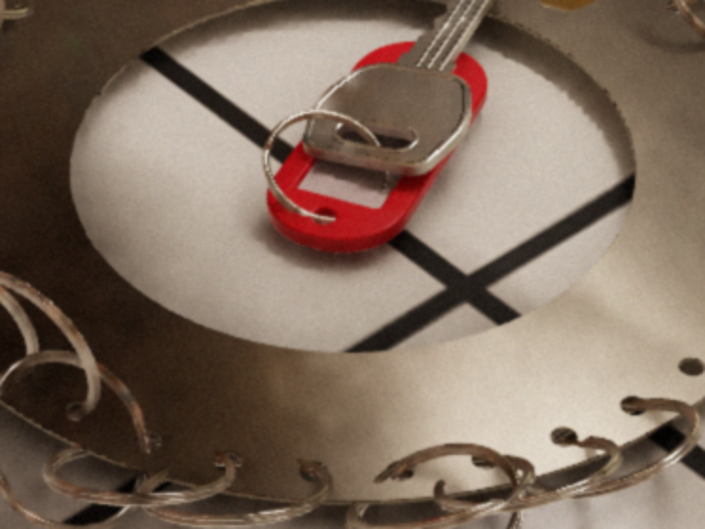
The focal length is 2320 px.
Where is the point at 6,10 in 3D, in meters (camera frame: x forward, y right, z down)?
(0.373, -0.055, -0.041)

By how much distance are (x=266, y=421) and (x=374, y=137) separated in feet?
0.194

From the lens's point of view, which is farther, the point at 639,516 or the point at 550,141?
the point at 550,141

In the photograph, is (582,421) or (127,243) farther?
(127,243)

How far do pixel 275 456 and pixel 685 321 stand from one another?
62 millimetres

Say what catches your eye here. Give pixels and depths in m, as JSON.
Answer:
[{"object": "silver key", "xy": [319, 201], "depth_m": 0.343}, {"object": "grey brown ring", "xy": [499, 399], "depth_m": 0.312}]

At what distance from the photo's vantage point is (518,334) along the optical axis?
0.321 m

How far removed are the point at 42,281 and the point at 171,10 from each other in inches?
2.62

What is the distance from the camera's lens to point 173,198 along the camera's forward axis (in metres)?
0.350

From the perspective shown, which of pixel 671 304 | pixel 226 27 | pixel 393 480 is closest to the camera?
pixel 393 480

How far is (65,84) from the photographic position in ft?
1.192

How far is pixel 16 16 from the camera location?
37.5 centimetres

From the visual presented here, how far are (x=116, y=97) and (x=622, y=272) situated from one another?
0.293 feet

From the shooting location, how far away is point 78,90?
14.27 inches

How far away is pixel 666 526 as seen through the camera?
30.1cm

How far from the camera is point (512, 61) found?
1.232 feet

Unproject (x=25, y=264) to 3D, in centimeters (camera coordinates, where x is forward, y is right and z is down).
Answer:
(33.2, -4.7, 0.0)

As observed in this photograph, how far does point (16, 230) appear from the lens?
0.338m
